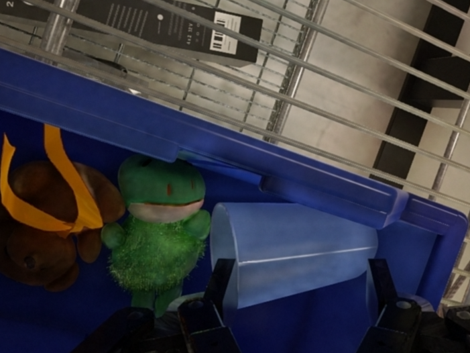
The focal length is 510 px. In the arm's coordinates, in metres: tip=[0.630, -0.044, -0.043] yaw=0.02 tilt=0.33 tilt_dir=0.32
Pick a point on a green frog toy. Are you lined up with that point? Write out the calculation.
Green frog toy: at (153, 189)
Spot straight below the gripper: (295, 269)
Gap right in the picture ≈ -0.058 m
Gap up in the picture ≈ 0.036 m
Picture right, in the arm's axes = (cos(yaw), sin(yaw)) = (cos(0.02), sin(0.02)) = (1.000, 0.020)
Picture up, in the arm's axes = (-sin(yaw), cos(yaw)) = (-0.020, 1.000)
Move = gap right · picture right + gap up · picture up = -0.058 · (1.000, 0.020) + 0.036 · (-0.020, 1.000) = (-0.059, 0.035) m
New position = tip + move = (0.630, -0.044) + (-0.059, 0.035) = (0.571, -0.009) m
Distance to move = √((-0.059)² + 0.035²) = 0.069 m
Lined up (within 0.02 m)? 0.069 ≥ 0.02, so no
